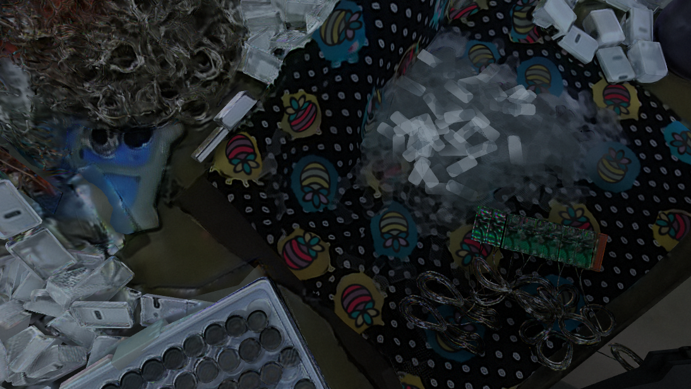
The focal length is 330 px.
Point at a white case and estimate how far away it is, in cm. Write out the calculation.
Pixel: (607, 55)
Edges: (594, 10), (625, 81)
Span in the image = √((625 - 594)² + (81 - 10)²) = 77 px
Physical span ≈ 5.6 cm
Distance = focal length × physical span / span in the image = 330 × 5.6 / 77 = 24.0 cm
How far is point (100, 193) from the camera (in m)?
0.212
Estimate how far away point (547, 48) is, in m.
0.236
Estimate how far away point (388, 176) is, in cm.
21.8
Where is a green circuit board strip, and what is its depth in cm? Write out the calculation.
Pixel: (537, 241)
Edges: (557, 223), (557, 370)
Span in the image = 370 - 223 = 147 px
Physical span ≈ 8.2 cm
Distance = focal length × physical span / span in the image = 330 × 8.2 / 147 = 18.4 cm
